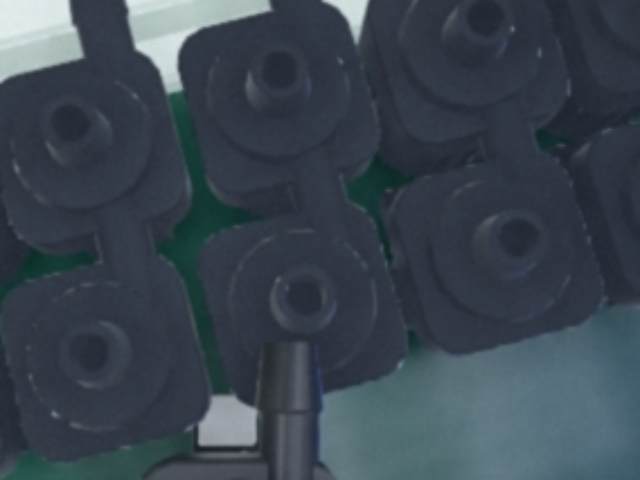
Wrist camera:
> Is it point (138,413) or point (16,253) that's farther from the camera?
Point (16,253), I'd say.
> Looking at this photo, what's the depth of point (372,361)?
The depth is 17.6 cm.
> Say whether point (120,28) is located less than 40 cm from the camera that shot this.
yes
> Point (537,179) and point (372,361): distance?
Roughly 5.3 cm.
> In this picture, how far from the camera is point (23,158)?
That's 17.6 cm.
